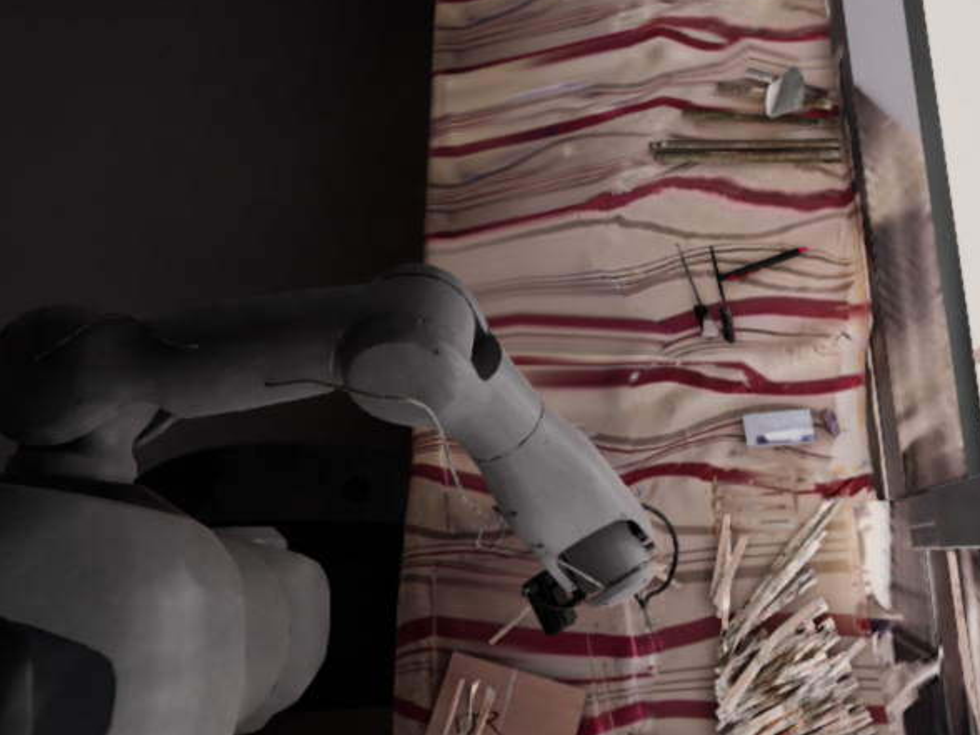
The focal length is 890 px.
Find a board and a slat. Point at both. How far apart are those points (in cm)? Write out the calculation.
Board: pixel (509, 724), depth ≈ 112.9 cm
Slat: pixel (797, 155), depth ≈ 133.0 cm
Offset in the image plane ≈ 84.6 cm
Depth offset = 133.0 − 112.9 = 20.1 cm
Total distance = √(offset in the image plane² + depth offset²) = √(84.6² + 20.1²) = 87.0 cm
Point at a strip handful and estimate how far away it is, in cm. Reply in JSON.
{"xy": [767, 585], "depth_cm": 115.5}
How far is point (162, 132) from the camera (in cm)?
229.2
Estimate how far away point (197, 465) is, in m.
1.67
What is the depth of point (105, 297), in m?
2.16
